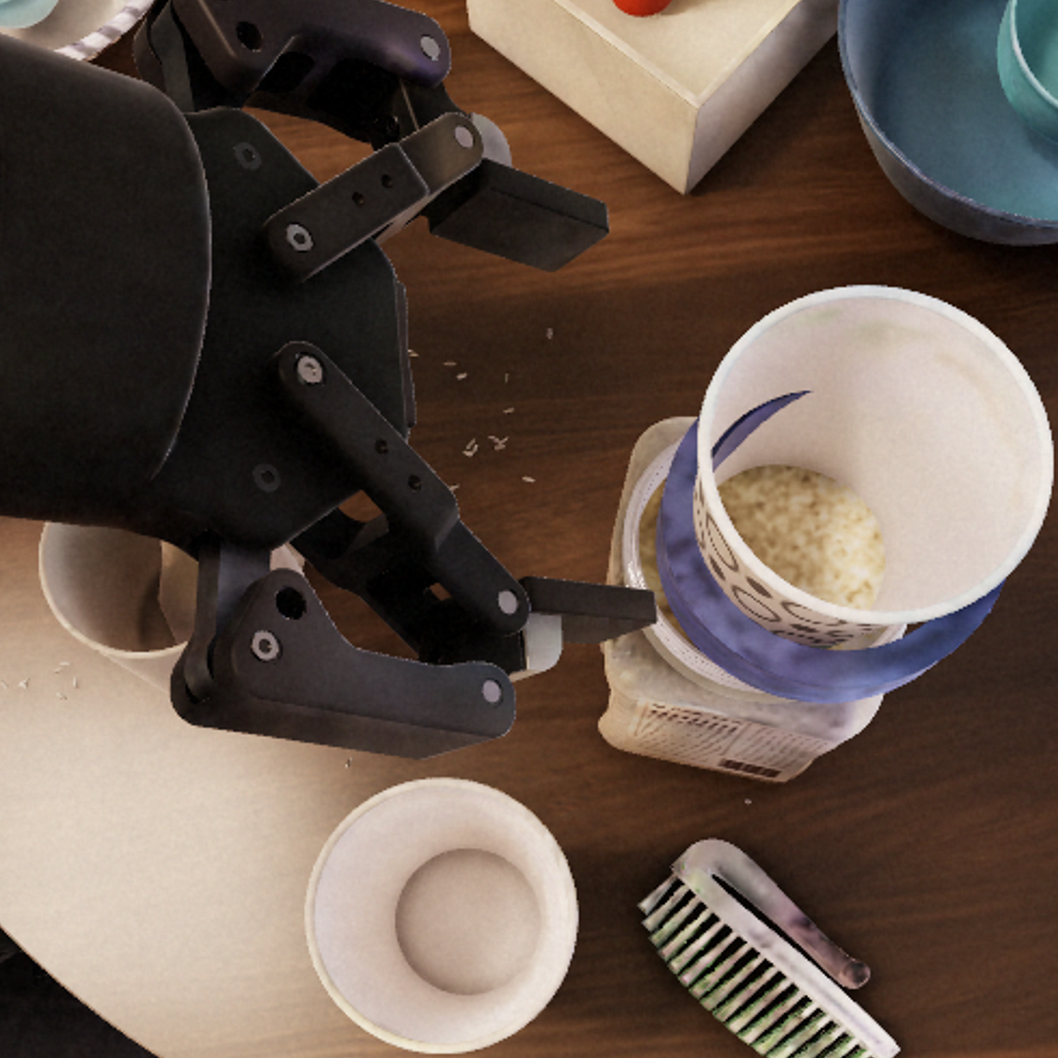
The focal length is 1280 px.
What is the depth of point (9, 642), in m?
0.56
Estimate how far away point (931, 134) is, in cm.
56.4
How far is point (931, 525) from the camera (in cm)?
37.3
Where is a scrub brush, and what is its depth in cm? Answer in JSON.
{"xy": [771, 901], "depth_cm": 49.8}
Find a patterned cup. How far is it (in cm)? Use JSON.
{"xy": [890, 415], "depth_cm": 36.8}
